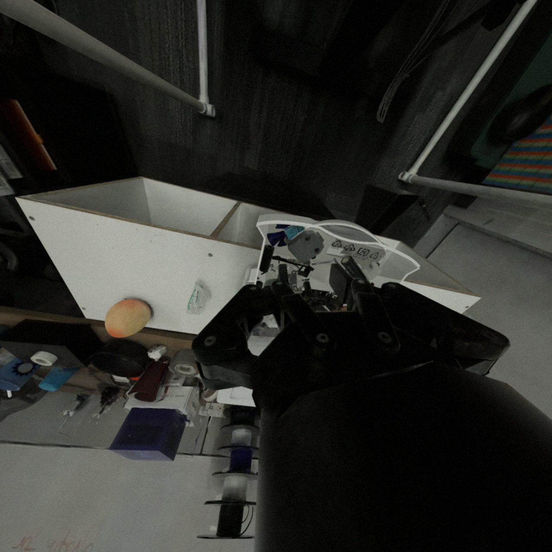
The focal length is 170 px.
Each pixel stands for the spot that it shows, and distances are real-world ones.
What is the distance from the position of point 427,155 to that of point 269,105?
0.800 metres

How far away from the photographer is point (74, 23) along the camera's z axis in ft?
2.149

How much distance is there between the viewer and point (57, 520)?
630 millimetres

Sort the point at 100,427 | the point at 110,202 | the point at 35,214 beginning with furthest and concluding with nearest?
the point at 100,427, the point at 110,202, the point at 35,214

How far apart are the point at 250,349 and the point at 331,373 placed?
0.552 ft

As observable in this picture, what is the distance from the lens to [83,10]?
25.17 inches

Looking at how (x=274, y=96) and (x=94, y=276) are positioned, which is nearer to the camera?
(x=94, y=276)

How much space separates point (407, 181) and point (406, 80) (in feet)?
1.324

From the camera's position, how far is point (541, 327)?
0.699 metres

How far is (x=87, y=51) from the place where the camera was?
1.083 ft

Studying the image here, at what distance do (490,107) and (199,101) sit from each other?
1.186 m

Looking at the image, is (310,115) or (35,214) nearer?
(35,214)

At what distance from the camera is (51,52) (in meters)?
0.698

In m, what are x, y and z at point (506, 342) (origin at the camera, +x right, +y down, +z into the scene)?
(0.097, 0.028, 0.072)

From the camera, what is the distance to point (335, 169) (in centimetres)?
92.2

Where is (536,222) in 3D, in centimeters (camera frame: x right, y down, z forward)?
(103.8, -21.4, 68.7)

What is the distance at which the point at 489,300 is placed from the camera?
86.4 centimetres
